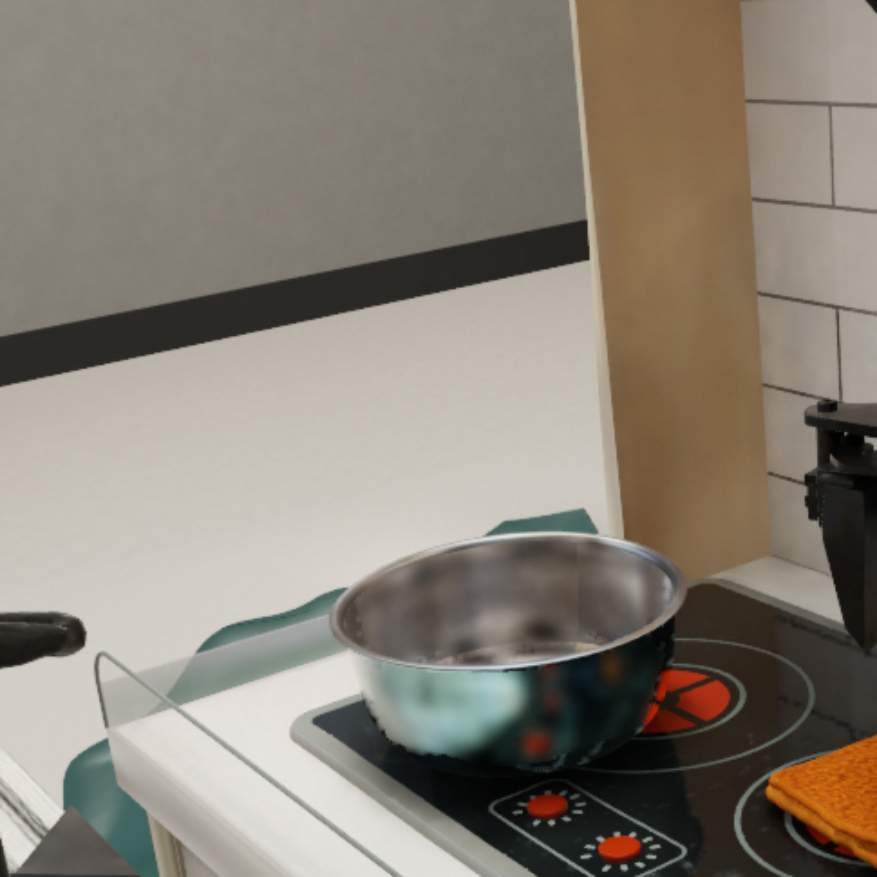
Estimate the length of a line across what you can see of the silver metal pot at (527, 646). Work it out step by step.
True size ~ 10.2 cm
Edges: (348, 654), (674, 654)
Size in pixels = 674 - 348 = 326 px
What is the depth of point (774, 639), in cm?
63.1
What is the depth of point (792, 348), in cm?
67.8
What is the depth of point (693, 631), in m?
0.644
